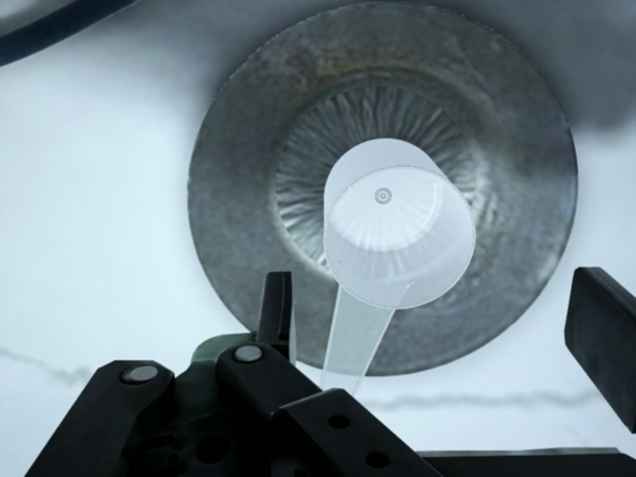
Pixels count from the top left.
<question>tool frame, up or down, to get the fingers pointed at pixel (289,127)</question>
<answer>up</answer>
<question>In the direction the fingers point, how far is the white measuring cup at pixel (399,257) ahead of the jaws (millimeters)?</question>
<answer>76</answer>
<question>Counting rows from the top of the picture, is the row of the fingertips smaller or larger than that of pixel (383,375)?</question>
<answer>smaller</answer>
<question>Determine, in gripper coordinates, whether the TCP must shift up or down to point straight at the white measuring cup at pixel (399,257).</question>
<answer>down</answer>
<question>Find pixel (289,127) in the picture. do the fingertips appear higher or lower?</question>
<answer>lower</answer>
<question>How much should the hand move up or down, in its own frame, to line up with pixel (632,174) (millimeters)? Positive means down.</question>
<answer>-8</answer>
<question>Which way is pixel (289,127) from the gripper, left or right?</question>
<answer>left</answer>
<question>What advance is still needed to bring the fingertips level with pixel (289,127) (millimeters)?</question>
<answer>86</answer>
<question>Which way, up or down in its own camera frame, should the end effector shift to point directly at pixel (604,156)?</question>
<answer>up</answer>
